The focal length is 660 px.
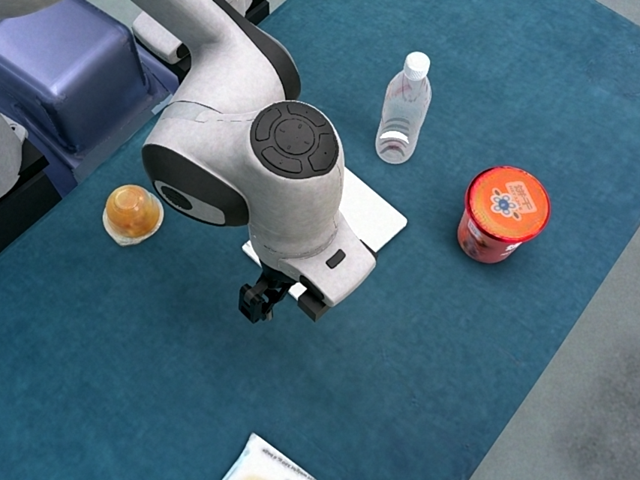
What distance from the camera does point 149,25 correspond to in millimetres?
719

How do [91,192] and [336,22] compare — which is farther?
[336,22]

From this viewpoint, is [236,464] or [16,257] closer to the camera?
[236,464]

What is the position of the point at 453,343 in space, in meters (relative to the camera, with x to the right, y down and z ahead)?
(0.191, 0.149, 0.940)

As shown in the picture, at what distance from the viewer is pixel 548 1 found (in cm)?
121.9

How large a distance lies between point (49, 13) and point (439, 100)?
26.90 inches

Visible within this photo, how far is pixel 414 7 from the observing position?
119.9 centimetres

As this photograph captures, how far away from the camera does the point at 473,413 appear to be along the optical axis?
90.1 centimetres

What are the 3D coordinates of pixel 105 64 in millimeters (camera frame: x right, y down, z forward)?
(-363, -298, 1106)

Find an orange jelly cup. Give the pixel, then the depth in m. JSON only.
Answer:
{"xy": [132, 219], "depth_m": 0.953}

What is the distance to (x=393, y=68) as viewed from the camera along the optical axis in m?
1.139

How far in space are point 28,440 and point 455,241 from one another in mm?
663

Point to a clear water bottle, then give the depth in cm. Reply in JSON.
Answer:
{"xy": [407, 106], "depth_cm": 91.7}

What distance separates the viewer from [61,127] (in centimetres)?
111.9

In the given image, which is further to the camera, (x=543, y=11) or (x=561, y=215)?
(x=543, y=11)

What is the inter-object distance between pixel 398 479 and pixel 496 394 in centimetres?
18.1

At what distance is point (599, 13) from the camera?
1.212 meters

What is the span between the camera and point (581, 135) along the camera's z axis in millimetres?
1099

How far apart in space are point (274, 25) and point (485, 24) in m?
0.382
